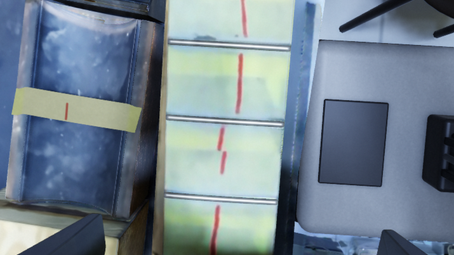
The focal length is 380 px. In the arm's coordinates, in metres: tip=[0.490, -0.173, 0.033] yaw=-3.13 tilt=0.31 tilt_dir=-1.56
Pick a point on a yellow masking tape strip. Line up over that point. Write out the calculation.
Yellow masking tape strip: at (56, 109)
Going straight down, the gripper lands at: (243, 196)
Error right in the image ≈ -0.102 m
Error up in the image ≈ 0.023 m
Image right, in the arm's axes = (cos(yaw), sin(yaw)) = (cos(-3.13), sin(-3.13)) = (-1.000, -0.012)
Image up, in the arm's axes = (-sin(yaw), cos(yaw)) = (0.012, -1.000)
Move = error right × image right + error up × image up = -0.102 × (-1.000, -0.012) + 0.023 × (0.012, -1.000) = (0.102, -0.022) m
Target = tip + move = (0.490, -0.173) + (0.102, -0.022) = (0.592, -0.195) m
Distance to move = √(0.102² + (-0.022)²) = 0.104 m
Already lined up (within 0.02 m)? 0.104 ≥ 0.02, so no
